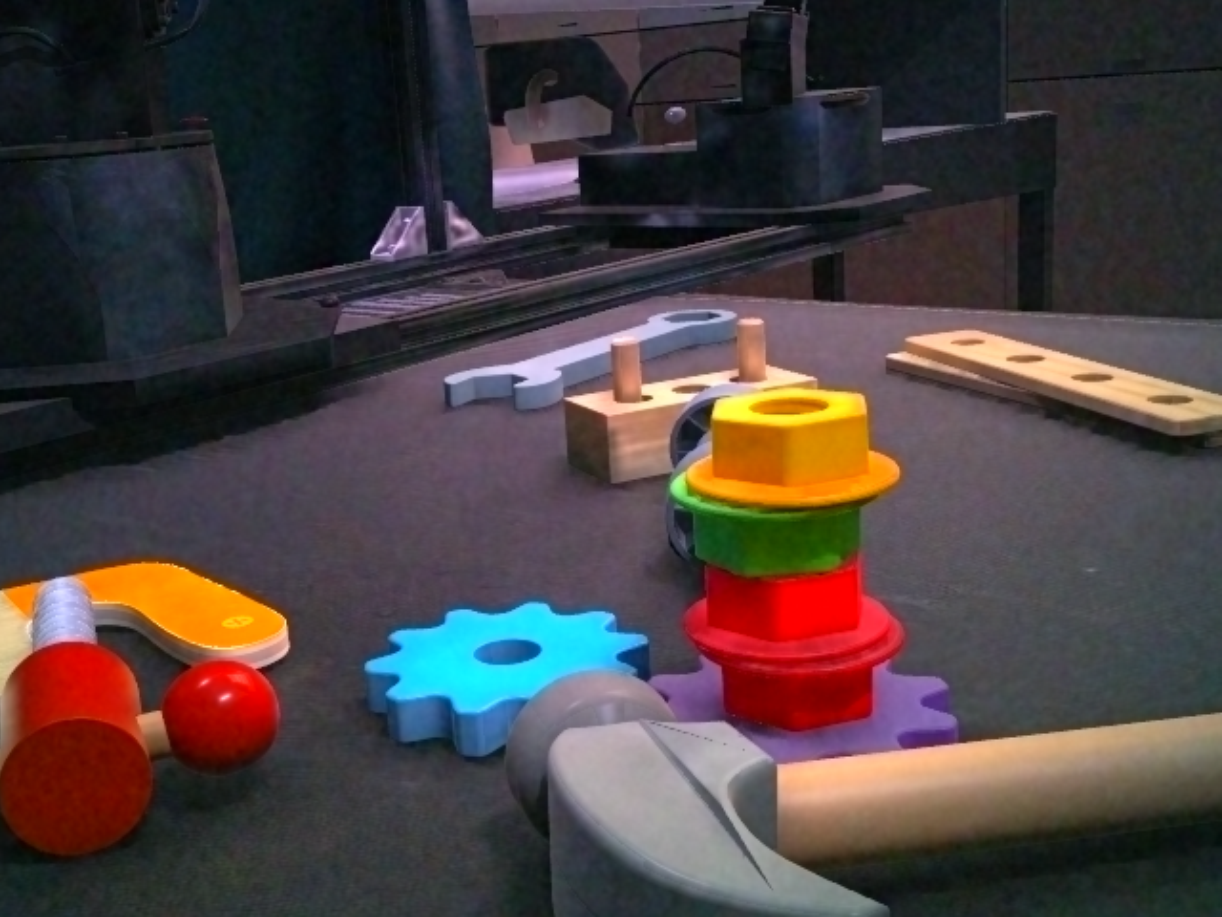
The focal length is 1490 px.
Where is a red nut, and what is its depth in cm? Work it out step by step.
Position in the image: (800, 635)
Edges: (683, 619), (879, 601)
Size in the image = sqrt((879 - 683)**2 + (619 - 601)**2) = 197 px
Real size ~ 3.3 cm
Distance = focal length * real size / size in the image = 1490 * 3.3 / 197 = 25.0 cm
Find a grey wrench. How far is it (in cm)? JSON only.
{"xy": [663, 329], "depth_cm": 61.7}
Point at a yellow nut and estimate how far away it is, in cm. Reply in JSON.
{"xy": [760, 428], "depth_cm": 23.2}
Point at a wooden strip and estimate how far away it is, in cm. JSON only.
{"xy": [1095, 388], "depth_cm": 44.9}
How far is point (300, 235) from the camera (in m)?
0.880
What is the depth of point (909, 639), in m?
0.301
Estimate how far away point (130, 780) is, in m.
0.239
